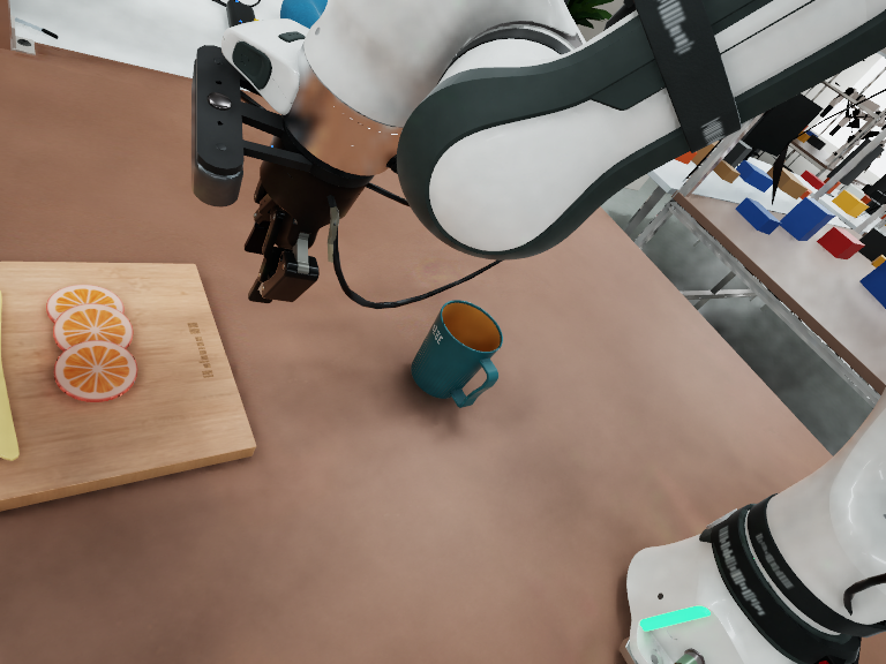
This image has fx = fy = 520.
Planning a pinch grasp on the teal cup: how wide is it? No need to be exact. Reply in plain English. It's about 9 centimetres across.
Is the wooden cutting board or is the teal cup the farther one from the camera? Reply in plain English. I think the teal cup.
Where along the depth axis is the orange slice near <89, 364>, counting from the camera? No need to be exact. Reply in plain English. About 43 centimetres.
